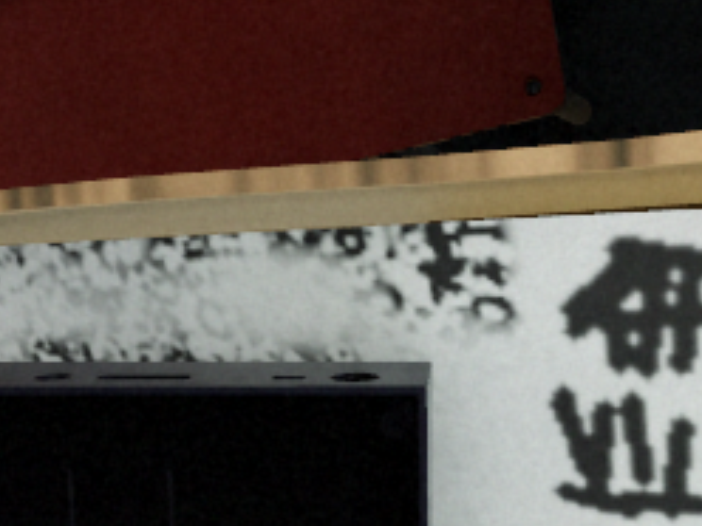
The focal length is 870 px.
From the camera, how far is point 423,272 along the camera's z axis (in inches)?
7.26

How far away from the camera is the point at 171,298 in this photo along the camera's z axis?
22.0cm

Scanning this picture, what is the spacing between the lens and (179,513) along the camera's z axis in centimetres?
18.8

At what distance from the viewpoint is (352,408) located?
0.182m

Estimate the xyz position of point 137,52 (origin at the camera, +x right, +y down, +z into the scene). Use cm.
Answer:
(-15.1, -15.1, 67.4)

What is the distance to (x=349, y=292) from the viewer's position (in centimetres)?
19.5

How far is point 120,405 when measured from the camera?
18.9 cm

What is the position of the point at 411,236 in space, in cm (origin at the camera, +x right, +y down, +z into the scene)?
(1.3, -0.5, 18.3)

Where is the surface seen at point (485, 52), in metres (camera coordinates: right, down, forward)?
(0.086, -0.131, 0.553)

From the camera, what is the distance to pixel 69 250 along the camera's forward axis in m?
0.230

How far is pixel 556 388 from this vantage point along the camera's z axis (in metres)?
0.179

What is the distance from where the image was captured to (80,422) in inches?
7.47

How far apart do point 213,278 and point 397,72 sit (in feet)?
1.299
